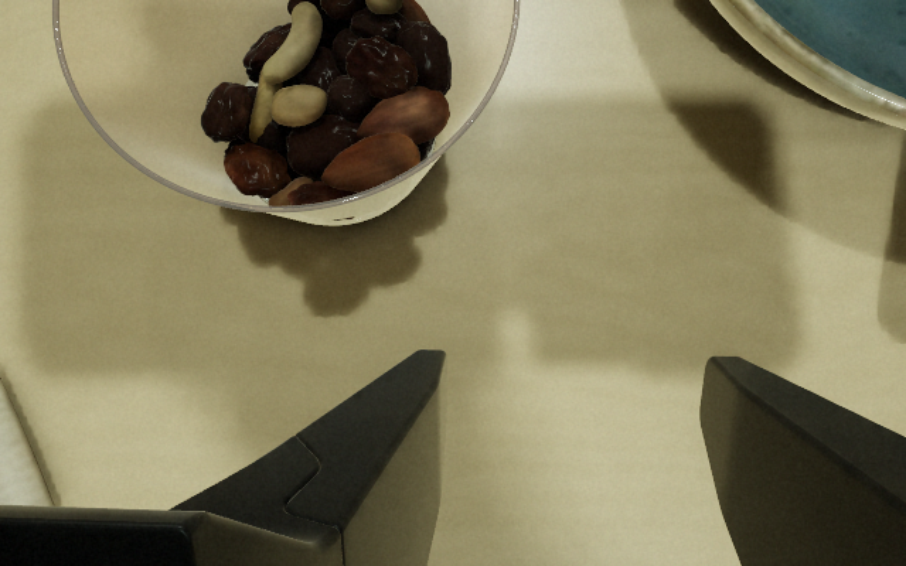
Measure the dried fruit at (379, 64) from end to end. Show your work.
Actual size ≈ 1.7 cm
Endpoints: (354, 43), (408, 90)
Size in pixels = √((408 - 354)² + (90 - 43)²) = 72 px
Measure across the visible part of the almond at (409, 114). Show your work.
Actual size ≈ 1.9 cm
Endpoints: (371, 111), (448, 117)
Size in pixels = √((448 - 371)² + (117 - 111)²) = 77 px
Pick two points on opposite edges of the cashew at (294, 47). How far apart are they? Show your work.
Actual size ≈ 2.2 cm
Endpoints: (276, 83), (315, 8)
Size in pixels = √((315 - 276)² + (83 - 8)²) = 85 px
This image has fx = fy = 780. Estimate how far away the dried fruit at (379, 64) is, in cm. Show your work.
Depth = focal length × actual size / size in pixels = 780 × 1.7 / 72 = 18.4 cm
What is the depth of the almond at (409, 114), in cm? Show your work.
Depth = focal length × actual size / size in pixels = 780 × 1.9 / 77 = 19.2 cm
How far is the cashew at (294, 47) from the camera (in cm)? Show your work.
Depth = focal length × actual size / size in pixels = 780 × 2.2 / 85 = 20.2 cm
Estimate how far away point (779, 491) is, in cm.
8.3
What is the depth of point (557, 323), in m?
0.20
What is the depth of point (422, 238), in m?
0.21
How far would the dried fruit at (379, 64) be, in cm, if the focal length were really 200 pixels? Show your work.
Depth = focal length × actual size / size in pixels = 200 × 1.7 / 72 = 4.7 cm
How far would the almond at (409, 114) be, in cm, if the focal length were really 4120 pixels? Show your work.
Depth = focal length × actual size / size in pixels = 4120 × 1.9 / 77 = 101.7 cm
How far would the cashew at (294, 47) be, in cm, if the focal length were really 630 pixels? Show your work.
Depth = focal length × actual size / size in pixels = 630 × 2.2 / 85 = 16.3 cm
